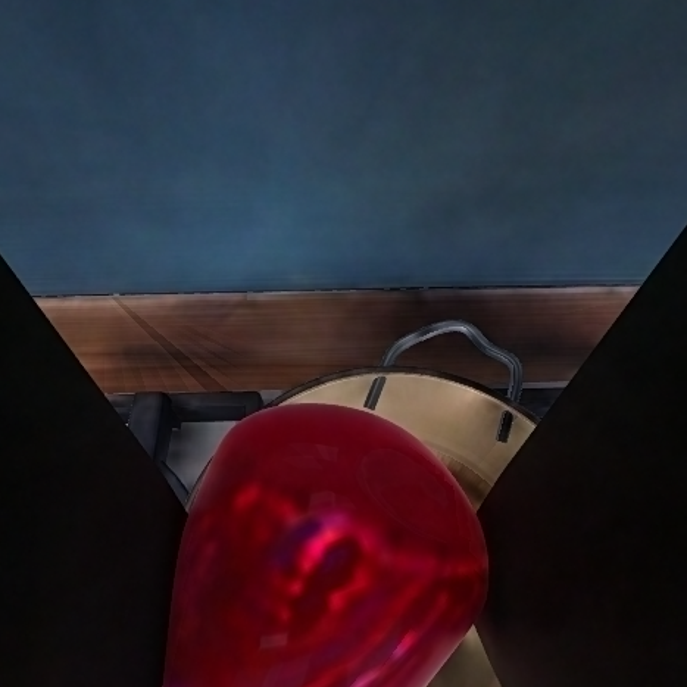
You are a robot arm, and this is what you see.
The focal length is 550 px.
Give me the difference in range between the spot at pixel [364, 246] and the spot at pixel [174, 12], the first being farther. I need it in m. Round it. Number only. 0.06
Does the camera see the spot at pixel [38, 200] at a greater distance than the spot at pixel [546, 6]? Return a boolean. True
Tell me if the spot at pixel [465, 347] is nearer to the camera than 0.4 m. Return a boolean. True
